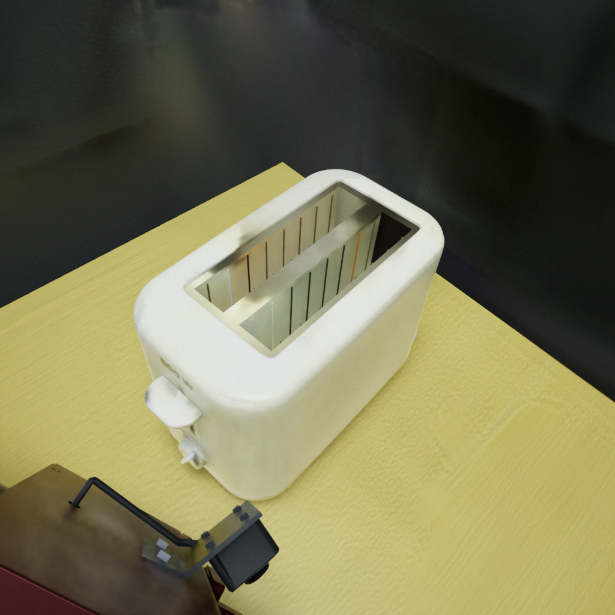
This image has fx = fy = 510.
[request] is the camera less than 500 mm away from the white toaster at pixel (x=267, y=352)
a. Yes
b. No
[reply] a
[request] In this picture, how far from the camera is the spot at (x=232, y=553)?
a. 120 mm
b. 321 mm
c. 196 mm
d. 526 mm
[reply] c
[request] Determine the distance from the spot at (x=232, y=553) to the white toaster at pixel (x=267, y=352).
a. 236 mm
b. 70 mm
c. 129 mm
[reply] c
